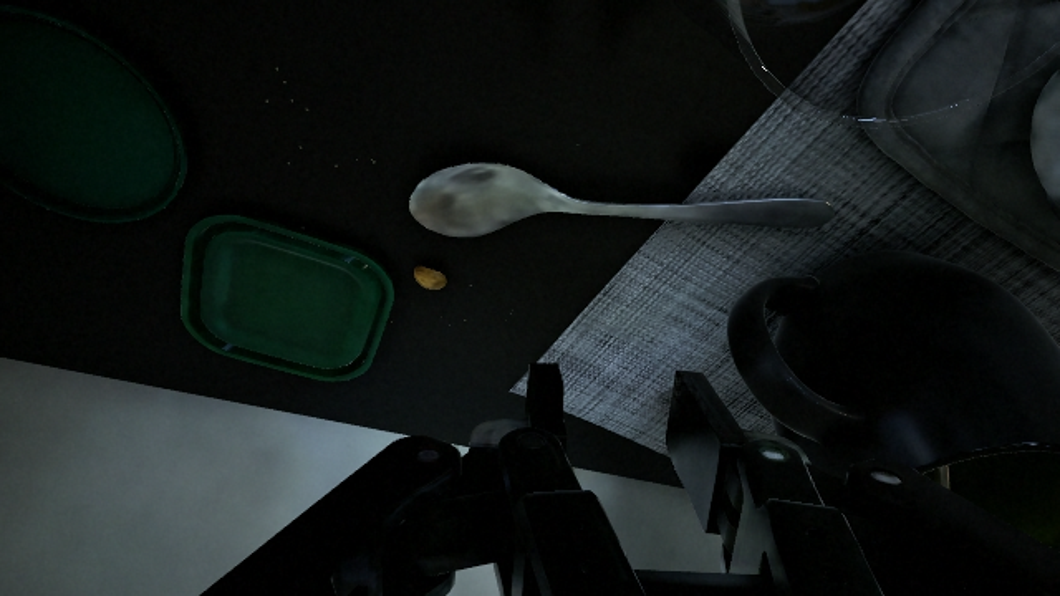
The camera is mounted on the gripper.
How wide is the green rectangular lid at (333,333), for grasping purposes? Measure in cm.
Maybe 9.0 cm.
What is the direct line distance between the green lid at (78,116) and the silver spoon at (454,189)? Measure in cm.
Somewhere around 14.1 cm.
